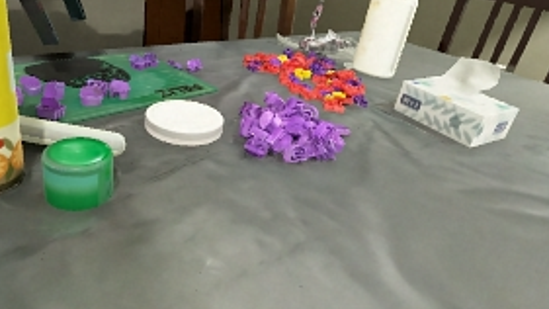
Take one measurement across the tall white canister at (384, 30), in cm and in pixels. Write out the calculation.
Physical span ≈ 9.6 cm
Edge pixels: (363, 24), (405, 37)
Apparent span = sqrt((405 - 363)^2 + (37 - 24)^2) = 44 px
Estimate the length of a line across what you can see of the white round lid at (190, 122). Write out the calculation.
Physical span ≈ 9.8 cm
Edge pixels: (145, 122), (222, 122)
Apparent span = 222 - 145 = 77 px
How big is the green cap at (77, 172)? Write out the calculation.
Physical span ≈ 6.8 cm
Edge pixels: (77, 136), (77, 210)
Apparent span = 210 - 136 = 74 px
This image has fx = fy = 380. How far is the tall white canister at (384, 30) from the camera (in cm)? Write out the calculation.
Distance from the camera = focal length * physical span / apparent span = 380 * 9.6 / 44 = 82.9 cm
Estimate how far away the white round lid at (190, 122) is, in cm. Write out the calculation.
Distance from the camera = focal length * physical span / apparent span = 380 * 9.8 / 77 = 48.4 cm
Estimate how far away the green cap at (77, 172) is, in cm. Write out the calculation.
Distance from the camera = focal length * physical span / apparent span = 380 * 6.8 / 74 = 34.9 cm
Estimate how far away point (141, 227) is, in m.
0.330
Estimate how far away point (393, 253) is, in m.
0.354
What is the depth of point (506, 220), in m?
0.437
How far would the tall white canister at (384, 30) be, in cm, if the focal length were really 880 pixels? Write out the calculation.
Distance from the camera = focal length * physical span / apparent span = 880 * 9.6 / 44 = 192.0 cm
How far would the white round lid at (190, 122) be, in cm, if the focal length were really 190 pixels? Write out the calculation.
Distance from the camera = focal length * physical span / apparent span = 190 * 9.8 / 77 = 24.2 cm
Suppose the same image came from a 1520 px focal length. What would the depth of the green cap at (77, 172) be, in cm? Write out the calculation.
Distance from the camera = focal length * physical span / apparent span = 1520 * 6.8 / 74 = 139.7 cm
